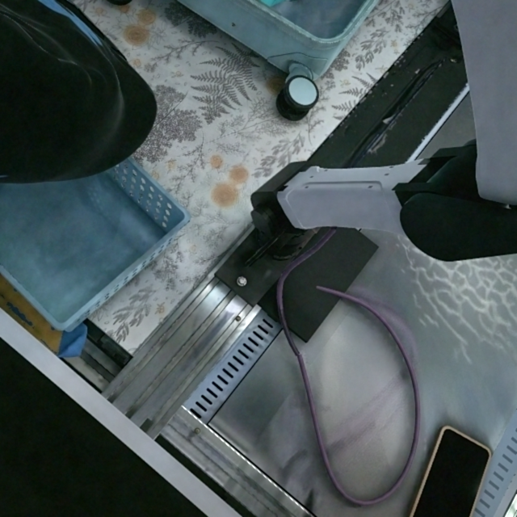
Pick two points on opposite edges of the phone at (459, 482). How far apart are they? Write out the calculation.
Physical span ≈ 8.1 cm
Edge pixels: (423, 469), (480, 490)
Span in pixels = √((480 - 423)² + (490 - 469)²) = 61 px
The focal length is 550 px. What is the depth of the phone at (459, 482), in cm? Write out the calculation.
Depth = focal length · physical span / span in pixels = 550 · 8.1 / 61 = 73.0 cm
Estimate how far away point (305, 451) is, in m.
0.715
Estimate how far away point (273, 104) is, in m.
0.878
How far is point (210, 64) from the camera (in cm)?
88.1
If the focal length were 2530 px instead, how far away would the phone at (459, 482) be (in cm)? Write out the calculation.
Depth = focal length · physical span / span in pixels = 2530 · 8.1 / 61 = 336.0 cm
